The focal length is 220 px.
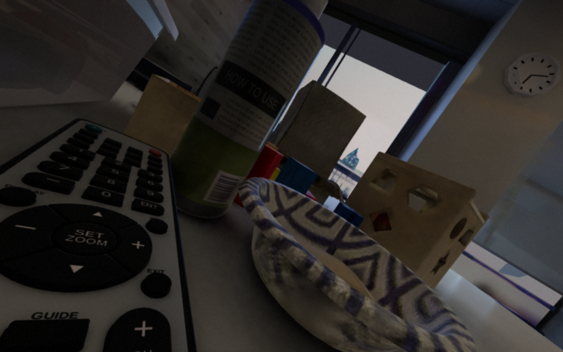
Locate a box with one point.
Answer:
(310,122)

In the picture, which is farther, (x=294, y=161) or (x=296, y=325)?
(x=294, y=161)

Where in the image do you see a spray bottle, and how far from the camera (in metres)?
(217, 159), 0.129 metres

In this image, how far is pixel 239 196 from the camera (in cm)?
11.2

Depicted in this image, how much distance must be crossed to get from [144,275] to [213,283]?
0.049m

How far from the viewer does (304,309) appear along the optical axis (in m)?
0.096

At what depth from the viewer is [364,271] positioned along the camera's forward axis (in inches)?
7.05

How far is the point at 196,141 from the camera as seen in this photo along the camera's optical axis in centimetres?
12.9

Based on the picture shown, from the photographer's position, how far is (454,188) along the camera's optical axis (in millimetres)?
269

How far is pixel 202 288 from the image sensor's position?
92mm

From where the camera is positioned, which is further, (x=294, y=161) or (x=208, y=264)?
(x=294, y=161)

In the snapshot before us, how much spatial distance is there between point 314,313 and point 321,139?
1.008 feet

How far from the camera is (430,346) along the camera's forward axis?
7.2 centimetres

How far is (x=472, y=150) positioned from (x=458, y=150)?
0.320 feet

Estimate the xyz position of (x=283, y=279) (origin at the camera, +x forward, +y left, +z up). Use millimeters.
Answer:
(100, -1, -47)

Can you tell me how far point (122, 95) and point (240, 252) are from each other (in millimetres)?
363

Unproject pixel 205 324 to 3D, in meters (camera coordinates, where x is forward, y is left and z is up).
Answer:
(0.078, 0.027, -0.053)

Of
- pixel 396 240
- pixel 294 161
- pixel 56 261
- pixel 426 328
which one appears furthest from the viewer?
pixel 396 240

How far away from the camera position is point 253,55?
12.0 cm
